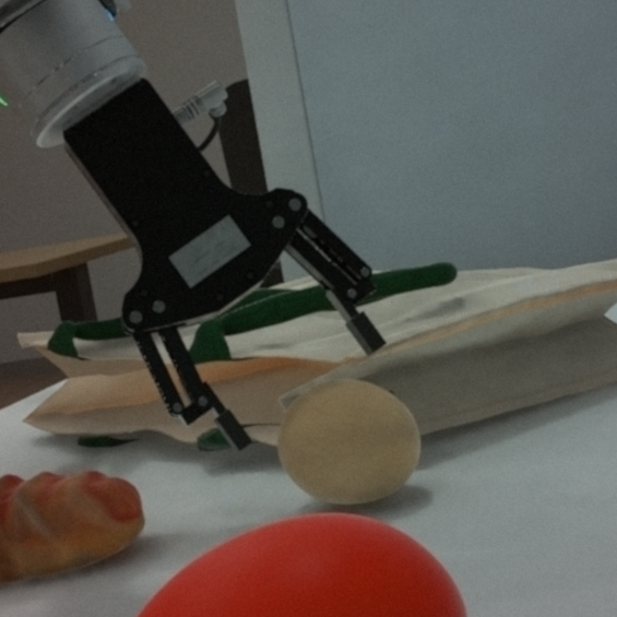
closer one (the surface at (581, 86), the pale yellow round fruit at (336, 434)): The pale yellow round fruit at (336, 434).
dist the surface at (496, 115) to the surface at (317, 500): 76.3 cm.
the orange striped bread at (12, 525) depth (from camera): 64.4 cm.
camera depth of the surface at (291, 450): 66.1 cm.
